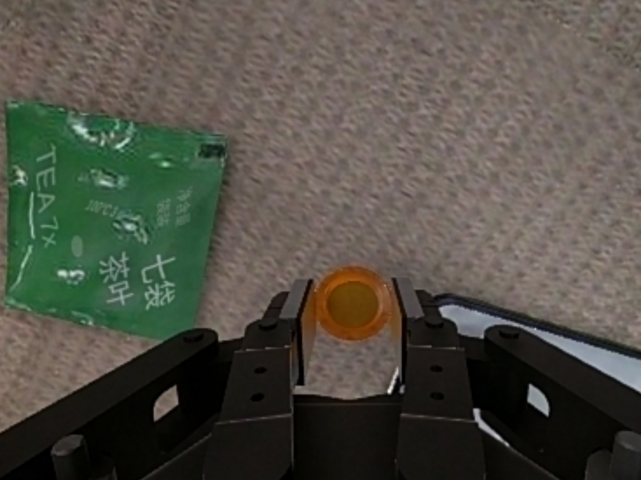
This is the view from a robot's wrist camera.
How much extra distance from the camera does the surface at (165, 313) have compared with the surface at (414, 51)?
35 mm
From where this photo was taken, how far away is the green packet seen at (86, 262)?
200 mm
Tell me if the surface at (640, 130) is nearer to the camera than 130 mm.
nope
